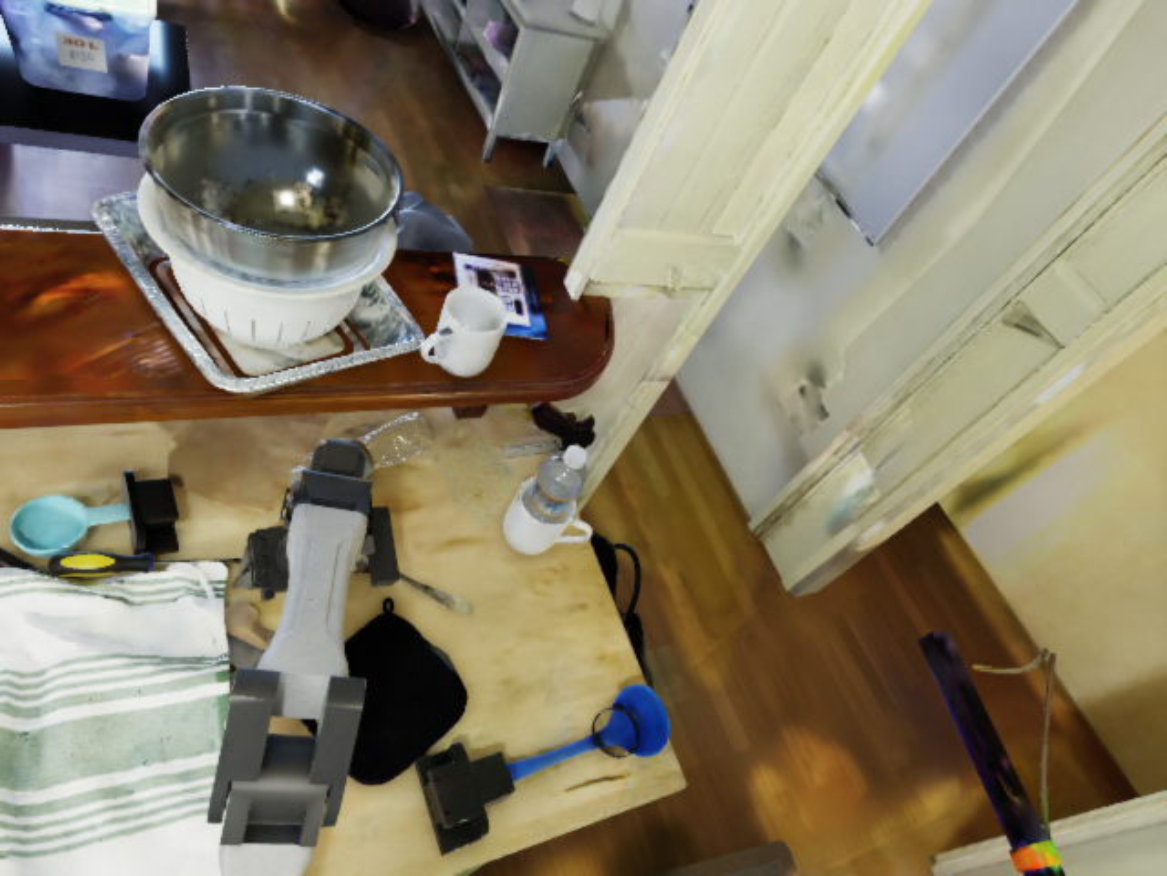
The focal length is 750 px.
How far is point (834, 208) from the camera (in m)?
2.185
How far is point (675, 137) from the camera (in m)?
1.014
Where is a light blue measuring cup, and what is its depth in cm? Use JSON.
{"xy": [66, 531], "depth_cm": 85.3}
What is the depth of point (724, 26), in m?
0.901
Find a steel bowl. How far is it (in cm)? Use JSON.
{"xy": [265, 212], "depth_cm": 91.7}
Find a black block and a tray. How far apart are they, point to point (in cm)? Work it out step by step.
Black block: at (460, 787), depth ≈ 80.7 cm
Tray: at (124, 225), depth ≈ 89.1 cm
Difference across the image ≈ 75.1 cm
Depth difference = 89.1 - 80.7 = 8.4 cm
Distance = √(difference across the image² + depth difference²) = √(75.1² + 8.4²) = 75.6 cm
